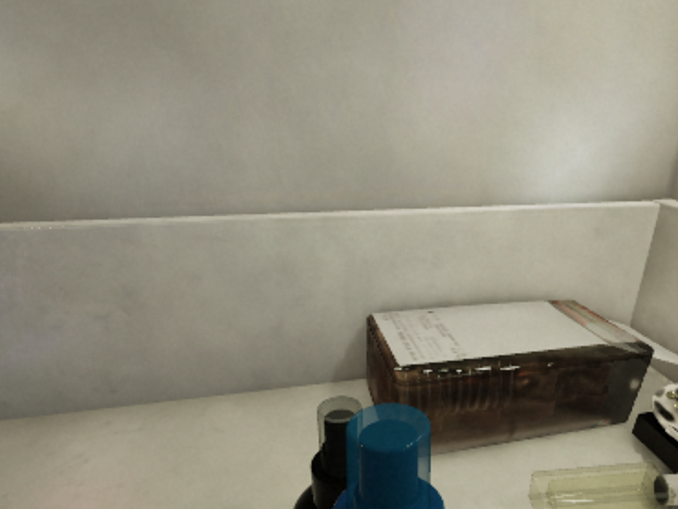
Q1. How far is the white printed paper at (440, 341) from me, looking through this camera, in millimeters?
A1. 354

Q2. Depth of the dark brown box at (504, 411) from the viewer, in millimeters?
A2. 318

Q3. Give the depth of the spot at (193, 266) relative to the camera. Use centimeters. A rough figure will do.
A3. 40

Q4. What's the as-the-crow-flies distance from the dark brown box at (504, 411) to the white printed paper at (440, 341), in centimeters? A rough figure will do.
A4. 7

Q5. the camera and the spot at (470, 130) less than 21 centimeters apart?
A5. no

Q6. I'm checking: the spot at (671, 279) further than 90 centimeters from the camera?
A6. no

